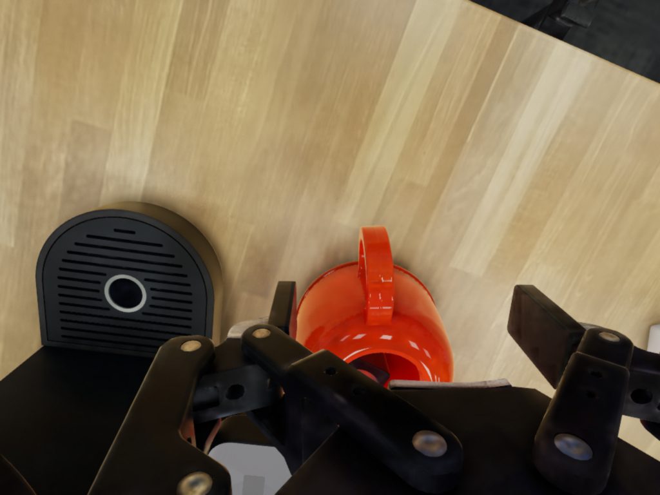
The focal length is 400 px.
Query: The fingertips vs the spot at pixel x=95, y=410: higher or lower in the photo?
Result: The fingertips are higher in the photo.
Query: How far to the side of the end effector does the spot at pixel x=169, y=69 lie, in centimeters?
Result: Close to 13.1 cm to the left.
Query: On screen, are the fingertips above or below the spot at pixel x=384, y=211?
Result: In the image, the fingertips are below the spot at pixel x=384, y=211.
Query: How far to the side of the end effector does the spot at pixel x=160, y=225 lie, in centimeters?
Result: Close to 13.8 cm to the left.
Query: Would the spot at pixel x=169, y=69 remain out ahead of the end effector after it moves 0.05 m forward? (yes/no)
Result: yes
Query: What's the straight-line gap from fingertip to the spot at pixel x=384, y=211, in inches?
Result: Looks like 4.9 in.
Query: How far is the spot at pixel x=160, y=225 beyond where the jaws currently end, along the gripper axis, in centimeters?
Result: About 9.3 cm along the axis.
